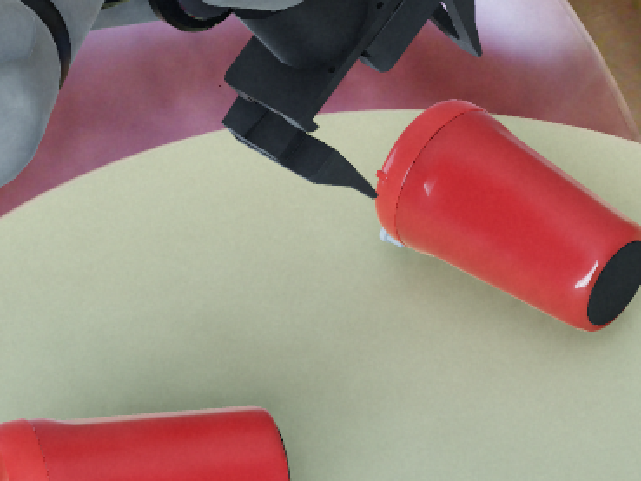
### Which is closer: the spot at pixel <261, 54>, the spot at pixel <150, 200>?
The spot at pixel <261, 54>

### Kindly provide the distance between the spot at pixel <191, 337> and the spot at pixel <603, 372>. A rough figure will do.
0.2 m

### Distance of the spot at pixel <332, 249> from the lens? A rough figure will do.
1.8 m

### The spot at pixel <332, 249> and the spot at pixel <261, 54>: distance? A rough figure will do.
0.2 m

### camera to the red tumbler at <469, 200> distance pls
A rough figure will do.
1.7 m

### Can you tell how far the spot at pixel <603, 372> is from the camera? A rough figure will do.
1.7 m

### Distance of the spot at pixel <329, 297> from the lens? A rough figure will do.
1.7 m

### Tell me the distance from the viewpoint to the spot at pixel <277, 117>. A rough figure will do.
1.6 m

